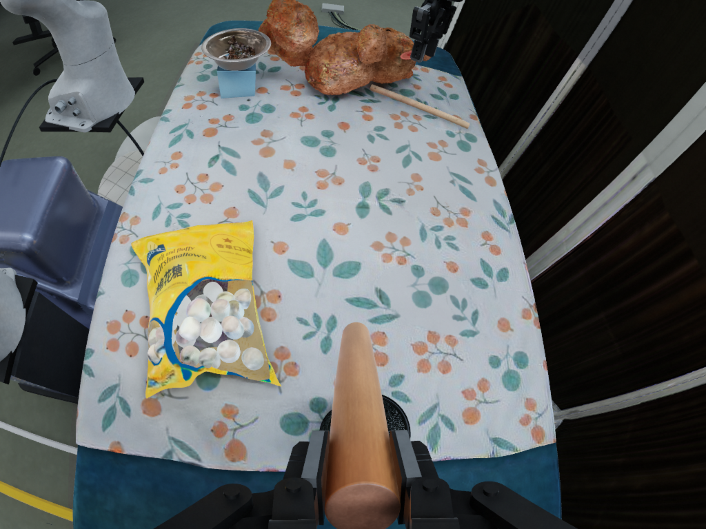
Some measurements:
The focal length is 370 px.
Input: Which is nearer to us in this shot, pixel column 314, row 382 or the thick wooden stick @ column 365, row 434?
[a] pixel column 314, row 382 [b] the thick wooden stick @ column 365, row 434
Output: [b] the thick wooden stick @ column 365, row 434
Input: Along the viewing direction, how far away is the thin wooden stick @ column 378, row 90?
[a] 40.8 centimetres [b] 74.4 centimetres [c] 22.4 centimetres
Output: [b] 74.4 centimetres
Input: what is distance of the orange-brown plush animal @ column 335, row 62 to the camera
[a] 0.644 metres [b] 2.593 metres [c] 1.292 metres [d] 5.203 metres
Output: [a] 0.644 metres
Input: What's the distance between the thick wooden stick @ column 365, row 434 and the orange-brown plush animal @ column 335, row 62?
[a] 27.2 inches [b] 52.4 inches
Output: [a] 27.2 inches
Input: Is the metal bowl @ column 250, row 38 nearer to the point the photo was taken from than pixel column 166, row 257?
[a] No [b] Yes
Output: [a] No
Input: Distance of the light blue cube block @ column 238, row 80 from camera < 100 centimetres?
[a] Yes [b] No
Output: [a] Yes
